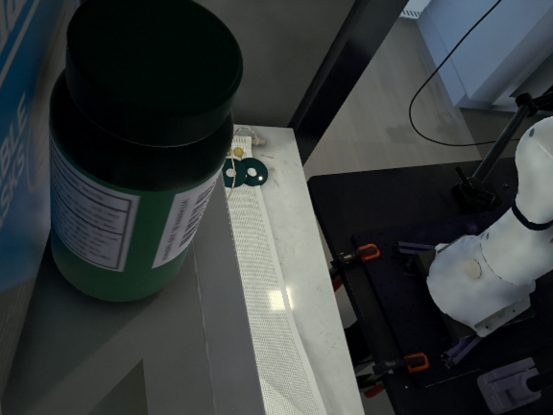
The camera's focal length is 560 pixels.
Is it pixel (334, 41) or pixel (164, 222) that's closer to the camera? Use a full sentence.
Answer: When pixel (334, 41) and pixel (164, 222) are compared by distance to the camera, the closer is pixel (164, 222).
I wonder if pixel (324, 222) is further away from the camera than pixel (166, 187). (Y/N)
Answer: Y.
Is it the case that pixel (297, 36) is closer to the camera than pixel (224, 149)? (Y/N)
Answer: N.
Could you tell me how far apart pixel (164, 222) and pixel (297, 36) really are? A rough figure will do. Use a full sentence.
Answer: Taking depth into account, pixel (164, 222) and pixel (297, 36) are 75 centimetres apart.
In this image, is pixel (108, 72) over 20 centimetres away from the camera? (Y/N)
Answer: N.
